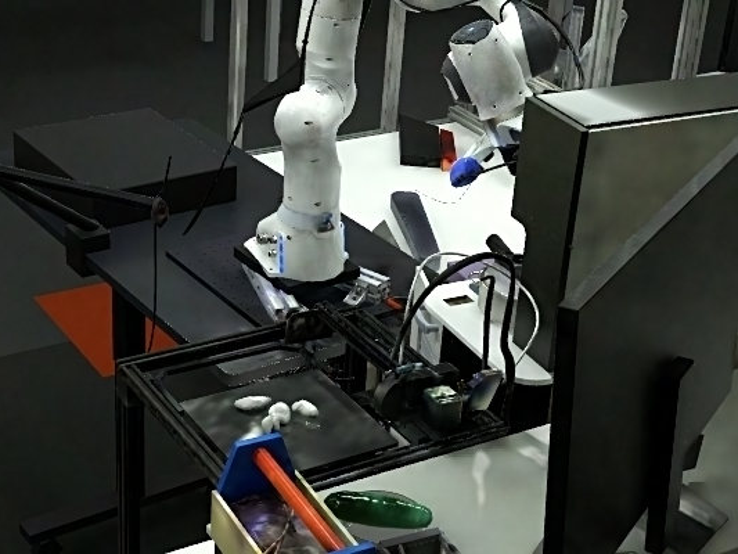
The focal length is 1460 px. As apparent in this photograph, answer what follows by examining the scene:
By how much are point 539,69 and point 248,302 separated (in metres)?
0.870

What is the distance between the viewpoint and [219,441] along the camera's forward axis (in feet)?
6.673

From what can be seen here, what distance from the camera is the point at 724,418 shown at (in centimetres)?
209.9

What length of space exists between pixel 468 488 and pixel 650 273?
465mm

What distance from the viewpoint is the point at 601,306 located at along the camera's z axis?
1.446 m

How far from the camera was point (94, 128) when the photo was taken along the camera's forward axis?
11.320ft

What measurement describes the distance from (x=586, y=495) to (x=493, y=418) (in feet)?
1.705

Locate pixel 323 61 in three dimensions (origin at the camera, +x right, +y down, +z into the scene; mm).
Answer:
(-83, -393, 2664)

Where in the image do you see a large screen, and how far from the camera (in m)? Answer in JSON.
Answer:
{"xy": [615, 382], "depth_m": 1.541}

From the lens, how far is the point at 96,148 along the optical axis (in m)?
3.335

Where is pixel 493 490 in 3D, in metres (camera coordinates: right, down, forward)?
(0.162, 0.278, 1.898)

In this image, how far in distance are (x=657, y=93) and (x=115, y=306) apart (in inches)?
75.74

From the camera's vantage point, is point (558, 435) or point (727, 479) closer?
point (558, 435)

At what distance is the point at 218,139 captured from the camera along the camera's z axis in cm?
368.3

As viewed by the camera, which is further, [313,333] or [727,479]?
[313,333]

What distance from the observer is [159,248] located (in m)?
3.096

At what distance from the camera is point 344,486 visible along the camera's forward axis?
1.883 metres

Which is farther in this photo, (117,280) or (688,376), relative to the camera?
(117,280)
